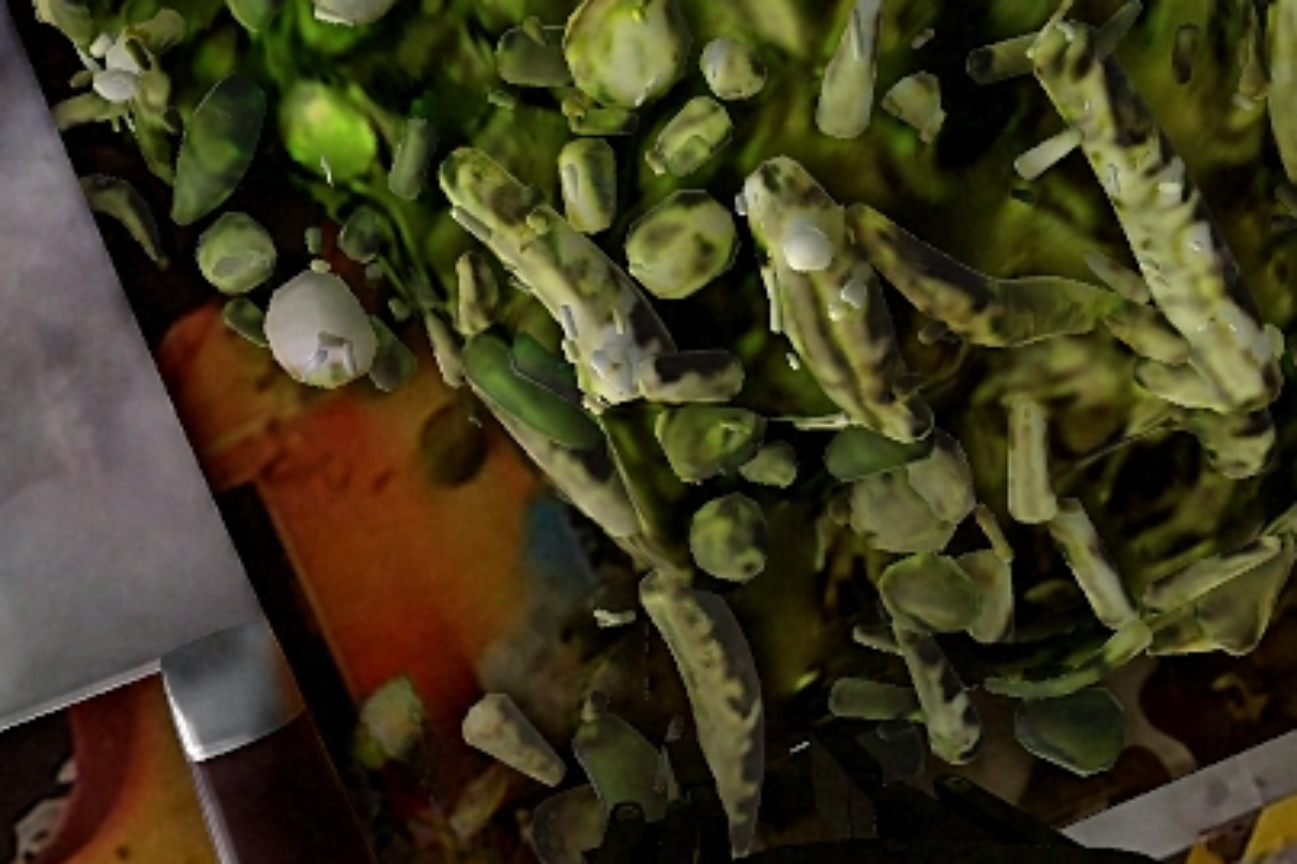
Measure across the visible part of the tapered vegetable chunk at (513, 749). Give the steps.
Actual size ≈ 2.6 cm
Endpoints: (475, 704), (542, 783)
Apparent size = √((542 − 475)² + (783 − 704)²) = 104 px
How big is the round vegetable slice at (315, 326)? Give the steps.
Actual size ≈ 2.8 cm
Endpoints: (282, 285), (356, 377)
Apparent size = √((356 − 282)² + (377 − 285)²) = 118 px
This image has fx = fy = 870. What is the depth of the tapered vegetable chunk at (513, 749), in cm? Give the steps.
Distance = focal length × actual size ÷ apparent size = 870 × 2.6 ÷ 104 = 21.8 cm
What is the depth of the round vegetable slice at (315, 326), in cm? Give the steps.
Distance = focal length × actual size ÷ apparent size = 870 × 2.8 ÷ 118 = 20.6 cm
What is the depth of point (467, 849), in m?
0.21
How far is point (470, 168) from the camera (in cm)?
17.1
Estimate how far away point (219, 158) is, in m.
0.19
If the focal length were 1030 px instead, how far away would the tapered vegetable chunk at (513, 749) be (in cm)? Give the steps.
Distance = focal length × actual size ÷ apparent size = 1030 × 2.6 ÷ 104 = 25.8 cm
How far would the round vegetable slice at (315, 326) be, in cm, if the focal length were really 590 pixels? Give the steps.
Distance = focal length × actual size ÷ apparent size = 590 × 2.8 ÷ 118 = 14.0 cm
